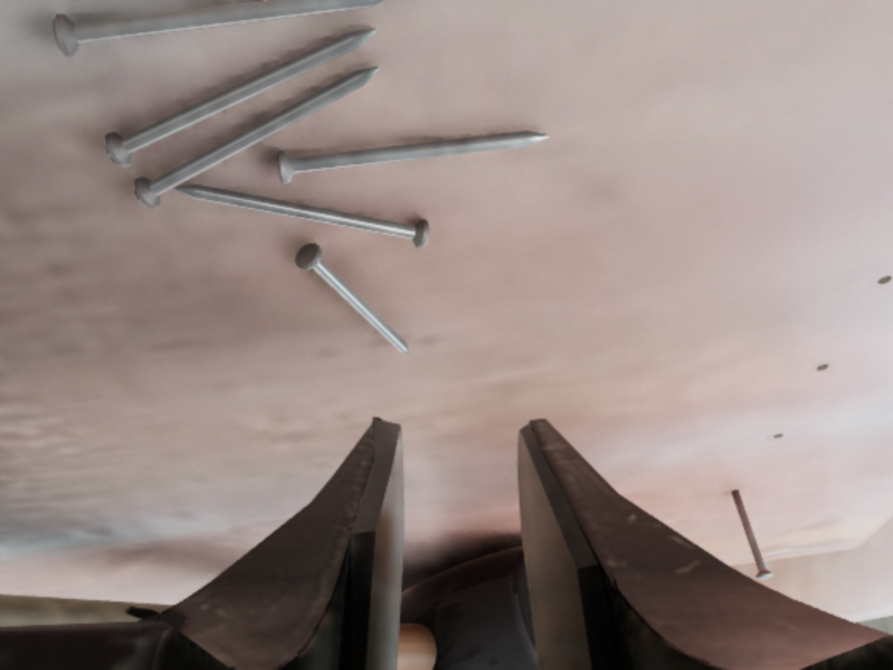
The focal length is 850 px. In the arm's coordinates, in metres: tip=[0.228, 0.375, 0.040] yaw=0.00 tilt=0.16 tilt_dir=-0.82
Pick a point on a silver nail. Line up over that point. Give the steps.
Silver nail: at (313, 259)
Where the gripper would land: (438, 298)
Error right in the image ≈ -0.020 m
Error up in the image ≈ 0.020 m
Image right, in the arm's axes = (cos(yaw), sin(yaw)) = (cos(0.00), sin(0.00)) = (1.000, 0.000)
Image up, in the arm's axes = (-sin(yaw), cos(yaw)) = (0.000, 1.000)
Move = error right · image right + error up · image up = -0.020 · (1.000, 0.000) + 0.020 · (0.000, 1.000) = (-0.020, 0.020) m
Goal = tip + move = (0.228, 0.375) + (-0.020, 0.020) = (0.208, 0.395) m
Distance to move = √((-0.020)² + 0.020²) = 0.028 m
Lined up already (within 0.02 m)? 0.028 ≥ 0.02, so no
